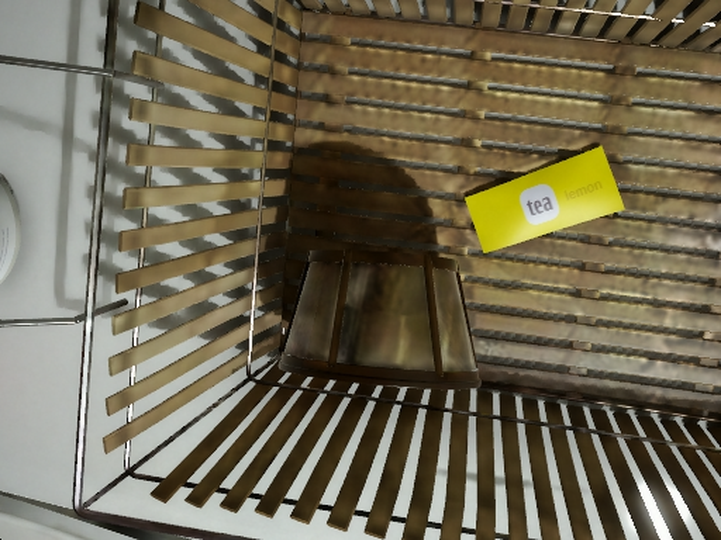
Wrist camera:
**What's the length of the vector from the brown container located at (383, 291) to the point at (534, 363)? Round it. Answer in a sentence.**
The brown container located at (383, 291) and the point at (534, 363) are 4 in apart.

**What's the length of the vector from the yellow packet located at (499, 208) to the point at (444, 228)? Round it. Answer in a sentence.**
The yellow packet located at (499, 208) and the point at (444, 228) are 1 in apart.

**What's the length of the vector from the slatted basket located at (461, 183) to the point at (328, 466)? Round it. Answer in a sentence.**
The slatted basket located at (461, 183) and the point at (328, 466) are 5 in apart.

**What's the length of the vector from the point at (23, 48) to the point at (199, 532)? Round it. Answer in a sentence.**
The point at (23, 48) and the point at (199, 532) are 9 in apart.

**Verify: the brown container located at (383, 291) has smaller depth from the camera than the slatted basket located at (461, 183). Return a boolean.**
True

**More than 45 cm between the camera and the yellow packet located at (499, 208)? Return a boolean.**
False

